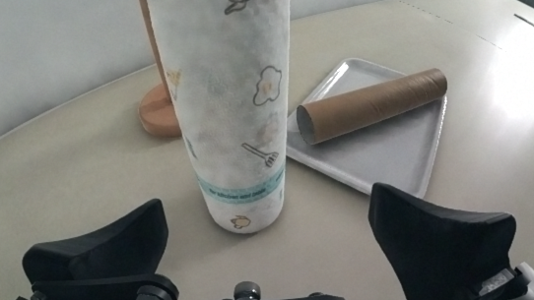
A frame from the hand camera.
[request] fingers to the spot at pixel x=321, y=220 how far
[reply] Roughly 15.8 centimeters.
[request] fingers to the brown cardboard tube at x=433, y=87 how far
[reply] Roughly 34.5 centimeters.
[request] fingers to the white paper towel roll at x=239, y=17 how far
[reply] Roughly 9.1 centimeters.
[request] fingers to the spot at pixel x=333, y=165 how far
[reply] Roughly 19.9 centimeters.
[request] fingers to the spot at pixel x=280, y=126 how far
[reply] Roughly 7.2 centimeters.
